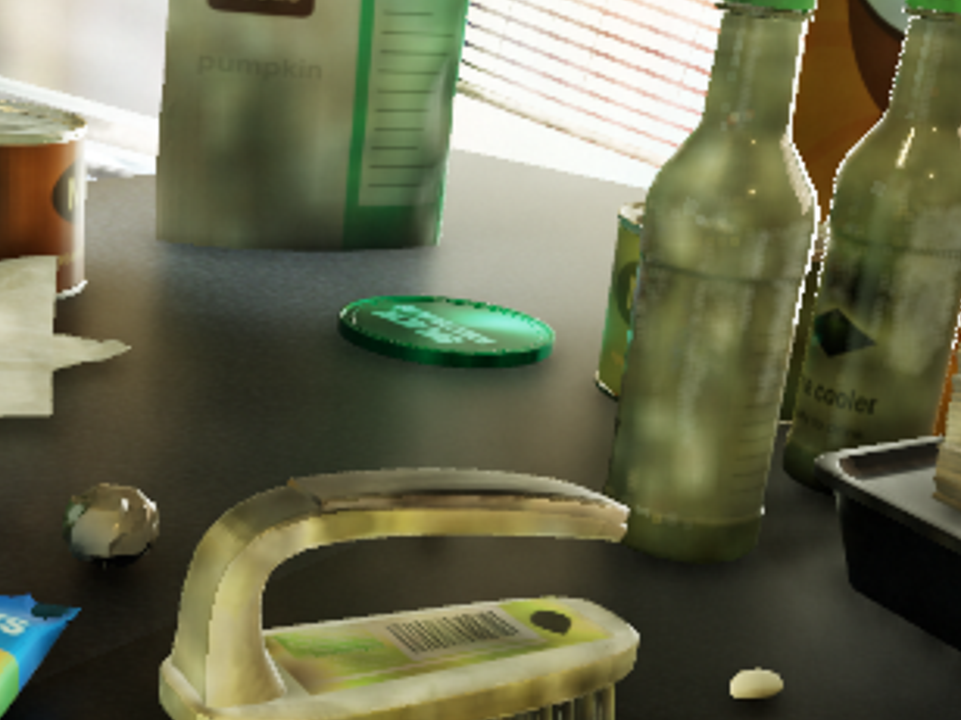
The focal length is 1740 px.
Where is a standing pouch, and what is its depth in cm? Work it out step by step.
Position in the image: (326, 48)
Edge pixels: (165, 44), (461, 67)
Size in pixels = √((461 - 165)² + (67 - 44)²) = 297 px
Actual size ≈ 14.0 cm
Distance from the camera = focal length × actual size / size in pixels = 1740 × 14.0 / 297 = 82.0 cm
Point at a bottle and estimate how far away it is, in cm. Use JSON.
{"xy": [897, 263], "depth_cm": 52.7}
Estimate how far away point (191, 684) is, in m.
0.330
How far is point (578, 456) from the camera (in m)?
0.575
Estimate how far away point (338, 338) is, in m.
0.679
